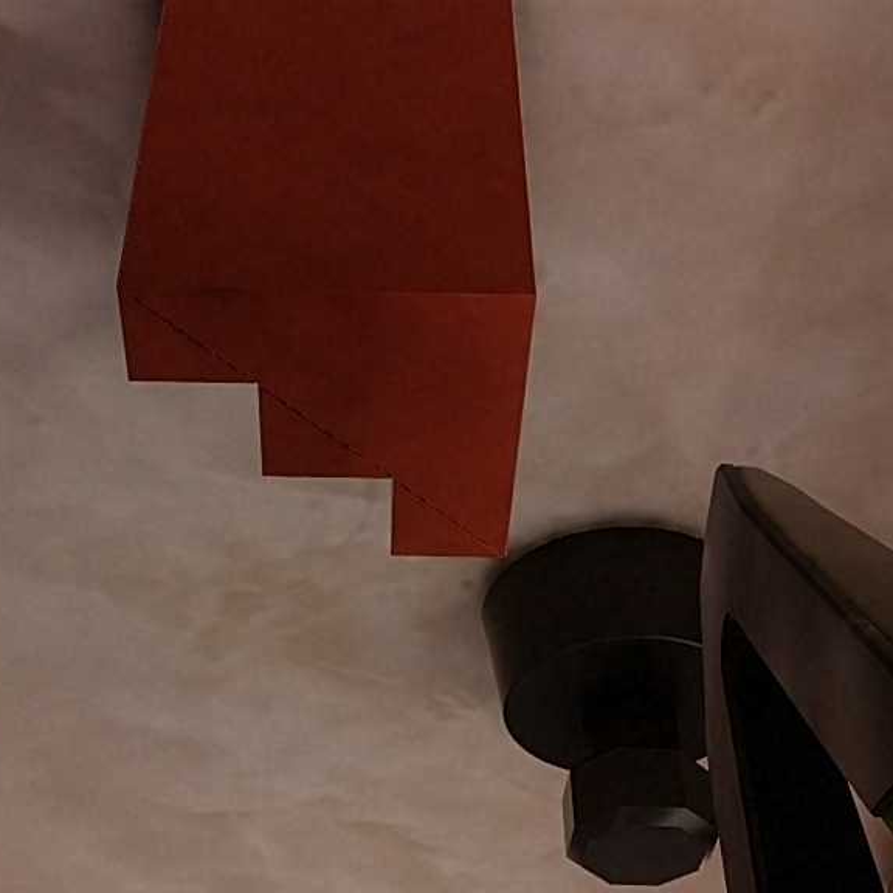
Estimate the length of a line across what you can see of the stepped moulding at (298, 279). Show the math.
Real size ≈ 4.0 cm
Edges: (118, 279), (536, 279)
Apparent size = 536 − 118 = 418 px
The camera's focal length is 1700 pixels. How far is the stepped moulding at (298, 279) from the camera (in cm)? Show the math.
Depth = focal length × real size ÷ apparent size = 1700 × 4.0 ÷ 418 = 16.3 cm
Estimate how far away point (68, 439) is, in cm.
25.8
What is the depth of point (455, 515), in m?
0.185
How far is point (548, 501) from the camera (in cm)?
26.7
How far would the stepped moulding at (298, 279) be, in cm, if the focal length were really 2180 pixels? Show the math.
Depth = focal length × real size ÷ apparent size = 2180 × 4.0 ÷ 418 = 20.9 cm
